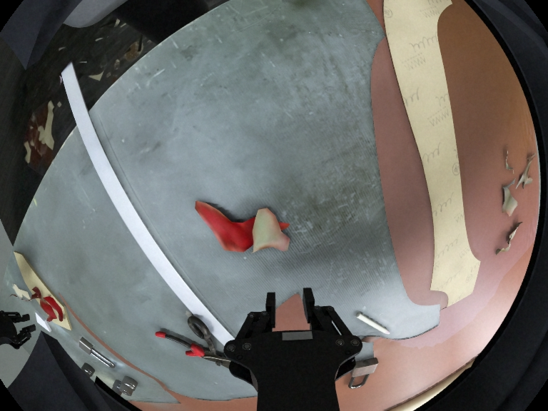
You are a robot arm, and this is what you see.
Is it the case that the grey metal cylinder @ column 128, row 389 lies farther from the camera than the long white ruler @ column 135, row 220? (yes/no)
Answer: Yes.
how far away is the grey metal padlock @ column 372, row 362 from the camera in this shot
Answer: Around 0.303 m.
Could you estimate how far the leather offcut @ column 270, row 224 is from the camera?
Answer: Around 0.229 m.
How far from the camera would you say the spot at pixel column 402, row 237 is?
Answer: Around 0.243 m.
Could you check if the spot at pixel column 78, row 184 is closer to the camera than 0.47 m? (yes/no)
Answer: Yes.
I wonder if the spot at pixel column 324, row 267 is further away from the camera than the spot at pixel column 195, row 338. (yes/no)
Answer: No.
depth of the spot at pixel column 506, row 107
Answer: Around 0.185 m.
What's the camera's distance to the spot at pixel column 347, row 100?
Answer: Around 0.199 m.
